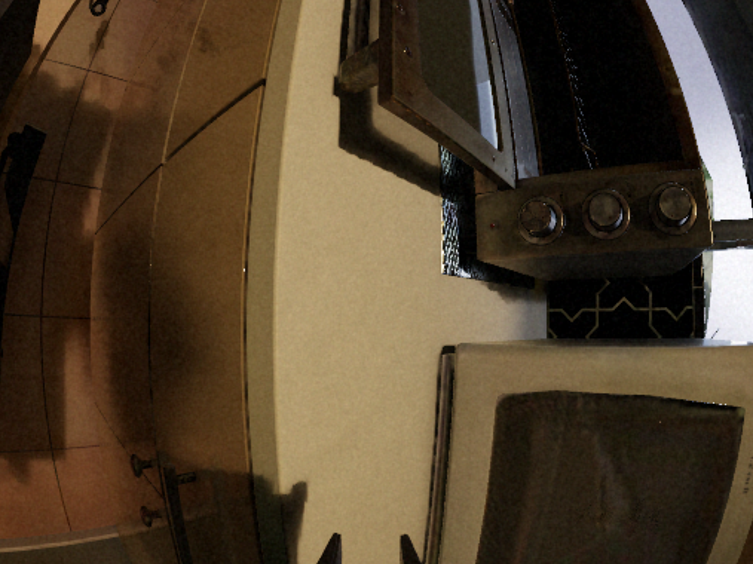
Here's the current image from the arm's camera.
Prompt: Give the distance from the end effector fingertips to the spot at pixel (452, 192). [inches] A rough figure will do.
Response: ~13 inches

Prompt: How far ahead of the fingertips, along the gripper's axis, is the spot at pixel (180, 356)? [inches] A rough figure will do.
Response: ~7 inches

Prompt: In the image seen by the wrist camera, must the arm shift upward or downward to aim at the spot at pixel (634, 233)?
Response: Up

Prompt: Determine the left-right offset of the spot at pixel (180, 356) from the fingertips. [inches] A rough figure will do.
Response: 7 inches to the left

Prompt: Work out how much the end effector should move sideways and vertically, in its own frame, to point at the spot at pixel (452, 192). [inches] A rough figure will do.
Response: 3 inches to the right, then 8 inches up

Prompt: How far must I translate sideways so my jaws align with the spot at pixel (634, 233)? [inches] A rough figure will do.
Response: 8 inches to the right

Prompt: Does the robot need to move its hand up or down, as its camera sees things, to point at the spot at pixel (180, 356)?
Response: Up

